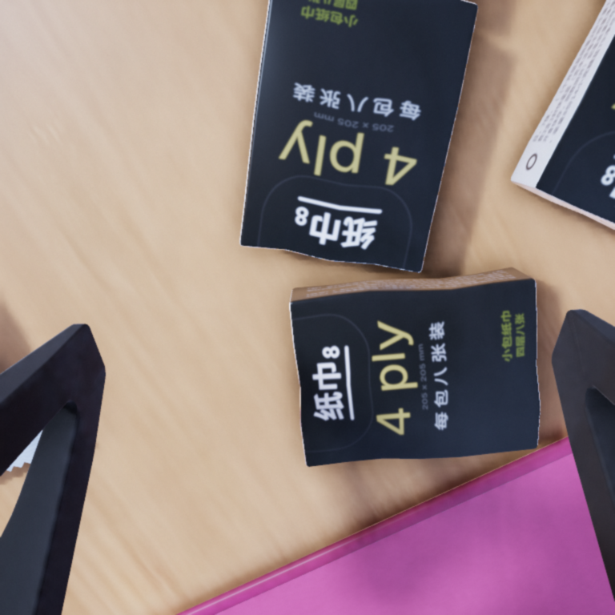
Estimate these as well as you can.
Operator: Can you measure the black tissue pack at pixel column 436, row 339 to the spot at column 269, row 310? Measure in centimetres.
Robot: 5.0 centimeters.
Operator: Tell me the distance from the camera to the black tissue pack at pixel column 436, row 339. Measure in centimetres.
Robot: 14.9 centimeters.
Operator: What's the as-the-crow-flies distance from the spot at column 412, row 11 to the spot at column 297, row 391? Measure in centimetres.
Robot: 10.6 centimeters.
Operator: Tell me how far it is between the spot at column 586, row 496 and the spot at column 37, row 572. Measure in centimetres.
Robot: 9.5 centimeters.
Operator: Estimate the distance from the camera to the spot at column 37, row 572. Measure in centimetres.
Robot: 9.4 centimeters.
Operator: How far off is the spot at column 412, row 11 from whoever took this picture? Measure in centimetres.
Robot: 13.0 centimeters.
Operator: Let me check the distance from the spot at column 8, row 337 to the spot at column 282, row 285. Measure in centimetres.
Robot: 8.4 centimeters.
